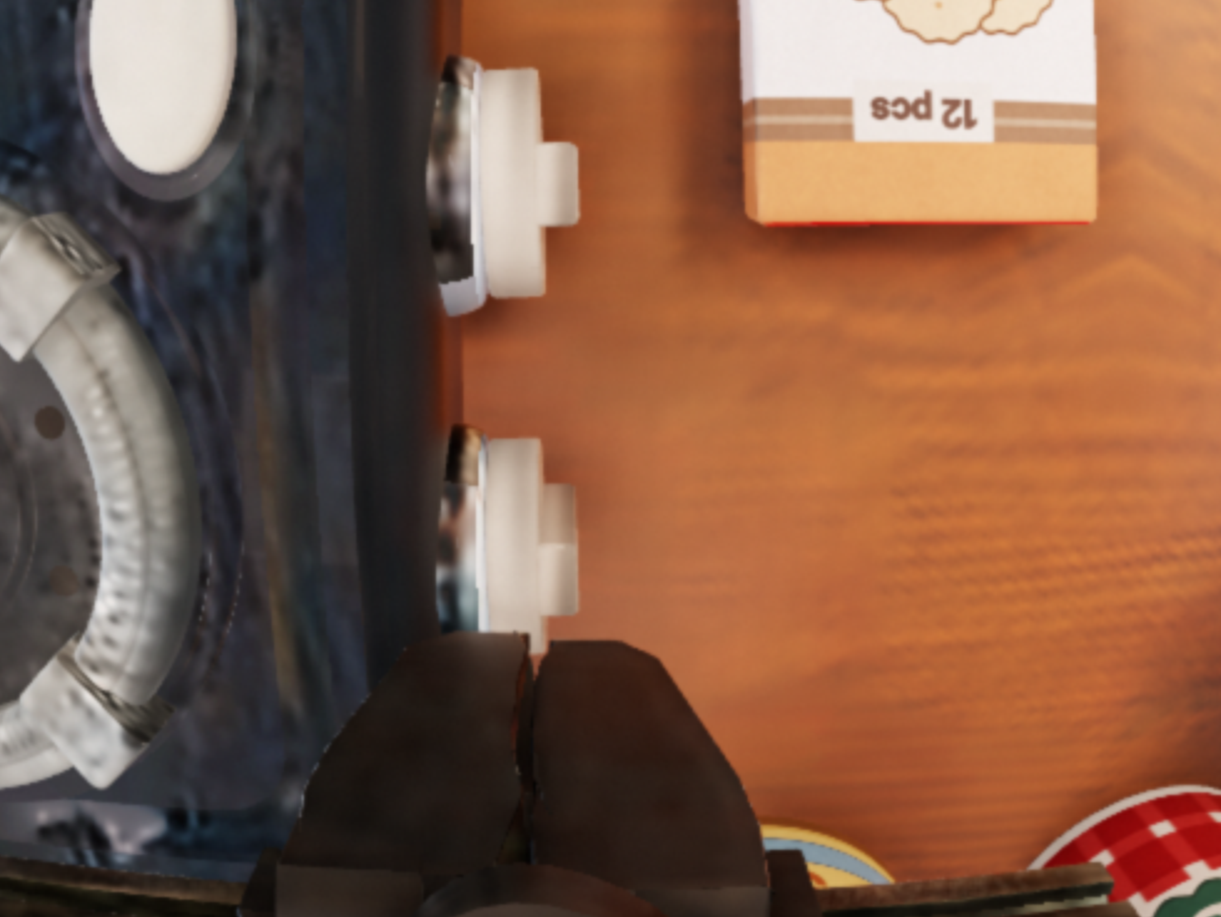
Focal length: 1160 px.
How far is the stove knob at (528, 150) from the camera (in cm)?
14.2
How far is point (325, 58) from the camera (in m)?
0.12
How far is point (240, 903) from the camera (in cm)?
8.3
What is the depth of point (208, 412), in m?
0.13
